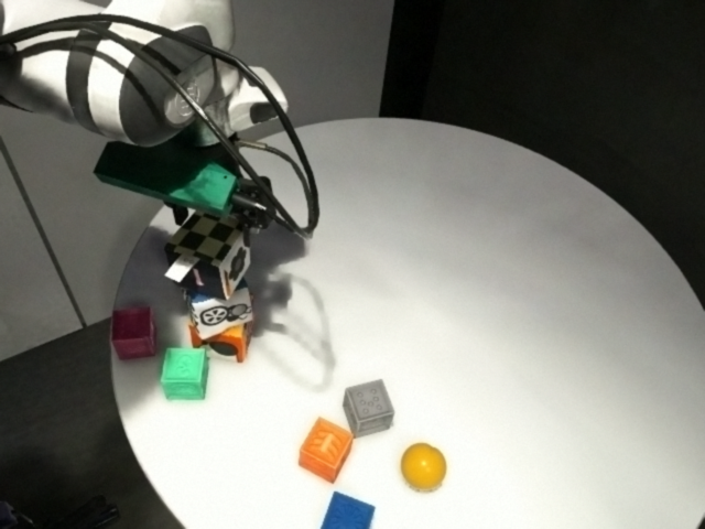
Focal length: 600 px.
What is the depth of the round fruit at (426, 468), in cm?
77.9
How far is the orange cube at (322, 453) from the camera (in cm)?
81.8
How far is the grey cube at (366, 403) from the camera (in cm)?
89.4
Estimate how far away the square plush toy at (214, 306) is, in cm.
80.0
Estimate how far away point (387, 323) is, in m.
0.976
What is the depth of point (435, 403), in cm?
89.0
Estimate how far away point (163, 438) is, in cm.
82.1
